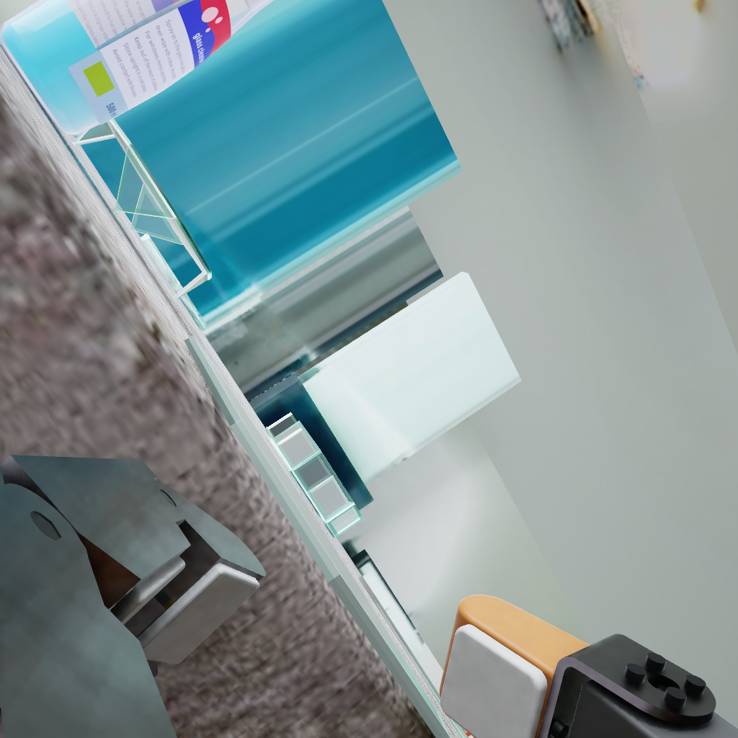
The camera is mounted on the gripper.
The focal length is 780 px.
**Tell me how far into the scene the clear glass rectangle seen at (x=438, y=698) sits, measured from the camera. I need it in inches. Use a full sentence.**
The clear glass rectangle seen at (x=438, y=698) has a depth from the camera of 28.3 inches.

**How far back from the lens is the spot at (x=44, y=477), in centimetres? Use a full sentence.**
The spot at (x=44, y=477) lies at roughly 10.8 centimetres from the camera.

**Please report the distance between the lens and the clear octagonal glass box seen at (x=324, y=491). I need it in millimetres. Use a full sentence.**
The clear octagonal glass box seen at (x=324, y=491) sits 870 millimetres from the camera.

